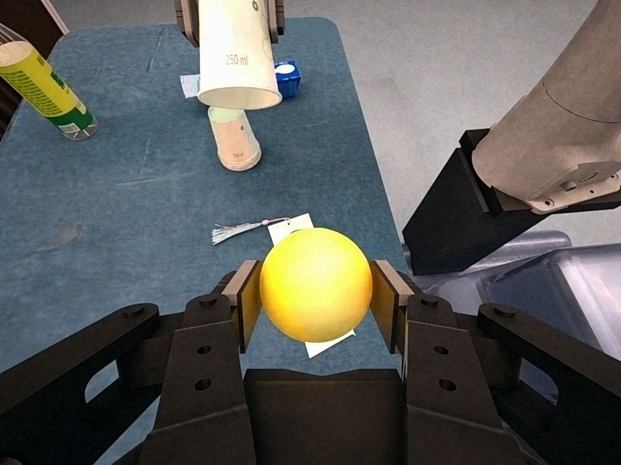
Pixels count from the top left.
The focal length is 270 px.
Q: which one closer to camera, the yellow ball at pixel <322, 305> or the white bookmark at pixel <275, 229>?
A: The yellow ball.
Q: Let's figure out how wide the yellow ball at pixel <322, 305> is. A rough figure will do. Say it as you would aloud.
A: Five centimetres.
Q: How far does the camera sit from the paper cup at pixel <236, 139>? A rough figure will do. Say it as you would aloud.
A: Forty-three centimetres.
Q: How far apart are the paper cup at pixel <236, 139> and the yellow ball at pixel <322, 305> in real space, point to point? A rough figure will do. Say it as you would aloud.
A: Forty centimetres.
